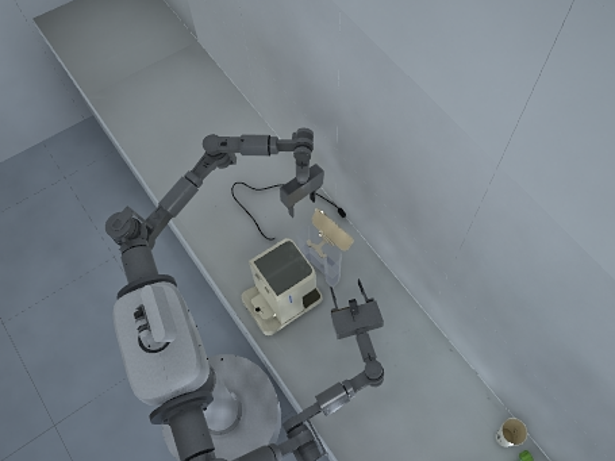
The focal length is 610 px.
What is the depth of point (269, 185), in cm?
262.5
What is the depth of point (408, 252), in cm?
217.8
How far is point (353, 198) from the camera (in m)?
2.358
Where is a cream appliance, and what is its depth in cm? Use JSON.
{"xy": [287, 264], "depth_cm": 214.8}
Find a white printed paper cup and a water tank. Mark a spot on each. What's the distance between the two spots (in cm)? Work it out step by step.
White printed paper cup: pixel (506, 434), depth ≈ 215.6 cm
Water tank: pixel (314, 241), depth ≈ 237.4 cm
Difference across the image ≈ 95.4 cm
Depth difference = 237.4 − 215.6 = 21.8 cm
Total distance = √(difference across the image² + depth difference²) = √(95.4² + 21.8²) = 97.9 cm
